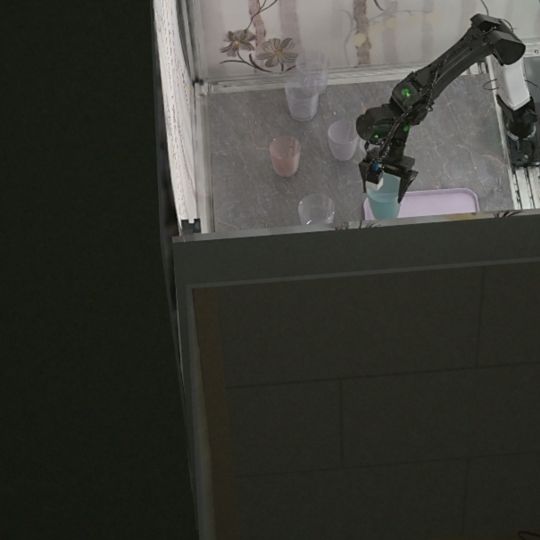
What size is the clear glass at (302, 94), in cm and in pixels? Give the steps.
Actual size ≈ 11.3 cm
Edge pixels: (302, 75), (302, 121)
Size in pixels = 121 − 75 = 46 px
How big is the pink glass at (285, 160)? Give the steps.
Actual size ≈ 9.8 cm
Edge pixels: (285, 135), (285, 176)
Size in pixels = 176 − 135 = 41 px
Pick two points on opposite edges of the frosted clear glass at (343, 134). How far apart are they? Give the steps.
Actual size ≈ 9.6 cm
Edge pixels: (343, 120), (343, 160)
Size in pixels = 160 − 120 = 40 px
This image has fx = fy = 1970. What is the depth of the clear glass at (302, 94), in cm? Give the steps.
Distance = focal length × actual size ÷ size in pixels = 1970 × 11.3 ÷ 46 = 483.9 cm
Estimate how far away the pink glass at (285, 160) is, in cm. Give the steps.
Distance = focal length × actual size ÷ size in pixels = 1970 × 9.8 ÷ 41 = 470.9 cm
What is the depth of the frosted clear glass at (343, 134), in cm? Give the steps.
Distance = focal length × actual size ÷ size in pixels = 1970 × 9.6 ÷ 40 = 472.8 cm
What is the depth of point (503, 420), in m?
3.80
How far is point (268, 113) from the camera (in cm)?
482.6
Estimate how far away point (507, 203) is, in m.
4.65
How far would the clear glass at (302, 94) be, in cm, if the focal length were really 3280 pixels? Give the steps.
Distance = focal length × actual size ÷ size in pixels = 3280 × 11.3 ÷ 46 = 805.7 cm
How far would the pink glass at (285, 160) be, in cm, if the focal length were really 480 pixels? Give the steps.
Distance = focal length × actual size ÷ size in pixels = 480 × 9.8 ÷ 41 = 114.7 cm
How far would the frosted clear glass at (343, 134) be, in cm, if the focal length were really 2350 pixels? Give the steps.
Distance = focal length × actual size ÷ size in pixels = 2350 × 9.6 ÷ 40 = 564.0 cm
